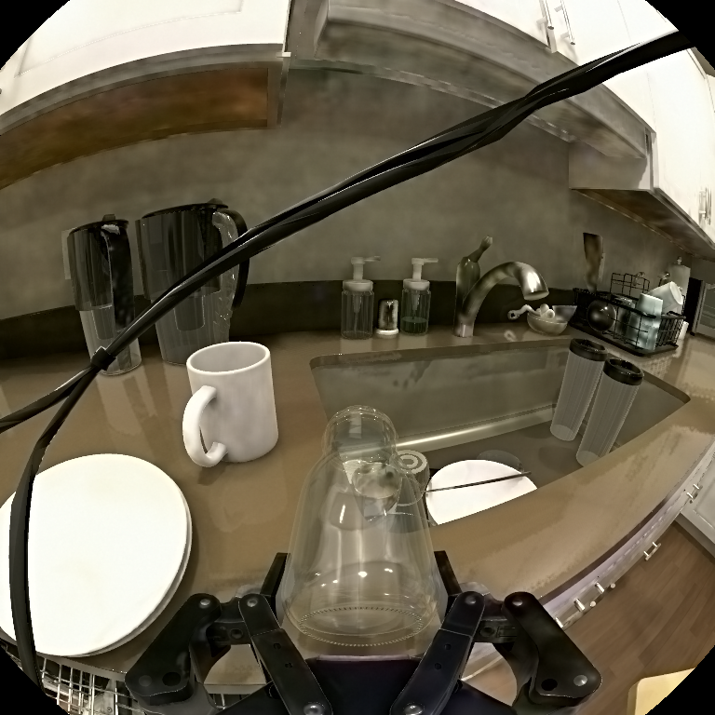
Tell me how far into the scene the pitcher at x=99, y=315 sits, measured from the camera. Reply in plain English.
The pitcher at x=99, y=315 sits about 39.3cm away.

Tell me how far into the scene point x=503, y=285 sits, measured from the camera. Reply in plain English.
Point x=503, y=285 sits about 77.2cm away.

Tell me how far into the scene the dish rack at x=605, y=323 sits, measured from the camera. Reply in plain English.
The dish rack at x=605, y=323 sits about 69.2cm away.

Tell me how far into the scene the tall clear container at x=609, y=422 sits, measured from the camera. Reply in plain English.
The tall clear container at x=609, y=422 sits about 49.7cm away.

Tell me how far into the scene point x=325, y=249 sits, measured from the camera. Reply in plain English.
Point x=325, y=249 sits about 63.9cm away.

Tell me how far into the scene the soap dispenser at x=411, y=304 sits, measured from the camera. Reply in plain English.
The soap dispenser at x=411, y=304 sits about 65.5cm away.

How far off is the white mug at x=245, y=378 from whoever took this picture? Reply in plain English.
25.8cm.

